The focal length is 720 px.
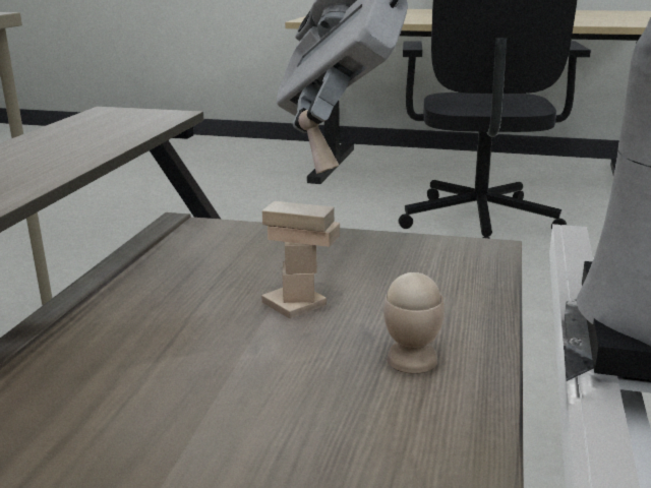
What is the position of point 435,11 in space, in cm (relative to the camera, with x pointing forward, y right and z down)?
(239.3, 36.4, -76.8)

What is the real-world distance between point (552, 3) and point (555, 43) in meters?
0.131

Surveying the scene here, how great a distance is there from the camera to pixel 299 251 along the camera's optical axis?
66.7 centimetres

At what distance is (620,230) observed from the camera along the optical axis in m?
0.580

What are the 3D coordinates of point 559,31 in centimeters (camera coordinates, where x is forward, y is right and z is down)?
(238.4, 77.1, -70.1)

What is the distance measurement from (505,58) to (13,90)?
5.036 feet

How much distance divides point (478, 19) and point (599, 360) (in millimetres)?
2026

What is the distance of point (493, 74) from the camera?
2.442 metres

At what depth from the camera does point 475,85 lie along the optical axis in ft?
8.231

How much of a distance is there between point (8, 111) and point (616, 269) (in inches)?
73.78

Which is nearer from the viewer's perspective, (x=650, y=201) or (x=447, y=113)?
(x=650, y=201)

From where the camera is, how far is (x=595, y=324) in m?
0.596

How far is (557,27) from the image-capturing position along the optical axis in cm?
238.0

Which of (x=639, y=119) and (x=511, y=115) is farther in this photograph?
(x=511, y=115)

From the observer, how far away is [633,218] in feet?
1.860

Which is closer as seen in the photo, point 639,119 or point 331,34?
point 639,119

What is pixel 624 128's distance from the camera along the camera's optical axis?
57.1 cm
